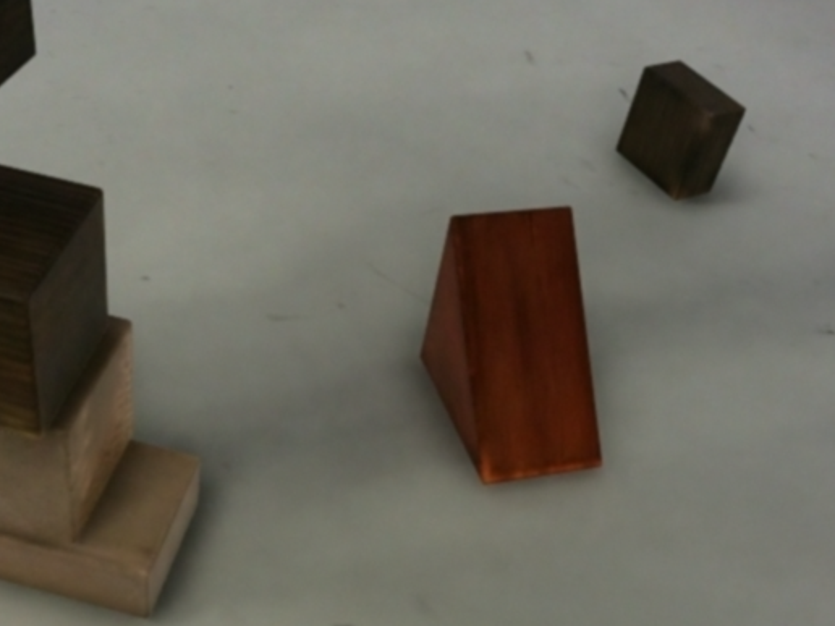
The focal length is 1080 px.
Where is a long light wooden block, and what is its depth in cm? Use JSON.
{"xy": [105, 558], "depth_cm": 19.5}
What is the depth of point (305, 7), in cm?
39.6
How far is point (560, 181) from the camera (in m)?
0.33
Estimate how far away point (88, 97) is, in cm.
33.5
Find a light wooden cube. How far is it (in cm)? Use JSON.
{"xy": [8, 476], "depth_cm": 18.6}
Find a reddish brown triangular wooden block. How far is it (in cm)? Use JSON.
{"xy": [491, 290], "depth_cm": 23.8}
